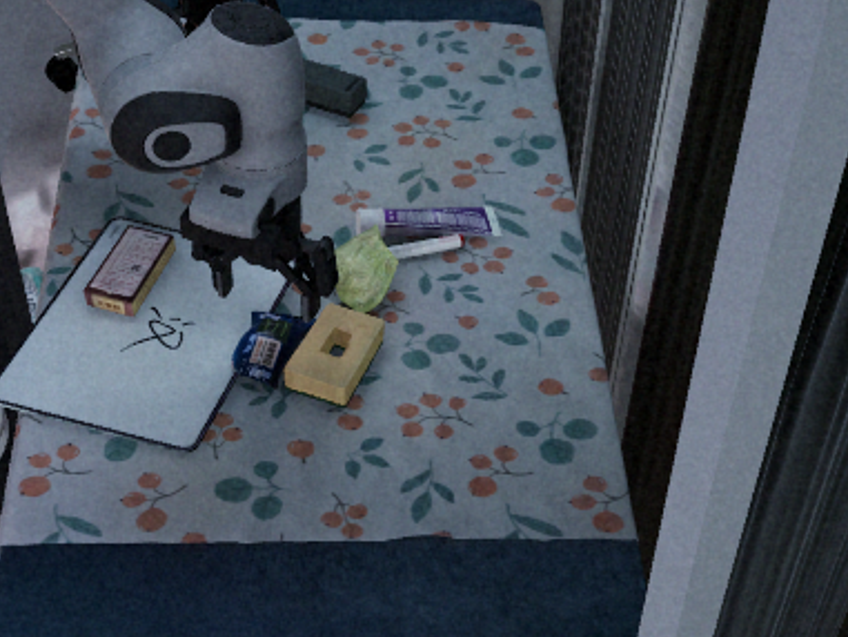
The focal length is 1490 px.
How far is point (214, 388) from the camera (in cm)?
154.3
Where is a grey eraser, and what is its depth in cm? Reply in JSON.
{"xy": [321, 92], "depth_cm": 185.4}
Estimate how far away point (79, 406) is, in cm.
151.2
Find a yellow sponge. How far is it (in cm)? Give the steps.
Position in the image: (319, 366)
Edge pixels: (305, 338), (365, 371)
Size in pixels = sqrt((365 - 305)^2 + (371 - 338)^2) = 68 px
Actual size ≈ 7.3 cm
Depth = focal length * actual size / size in pixels = 1490 * 7.3 / 68 = 160.0 cm
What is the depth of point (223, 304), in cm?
162.8
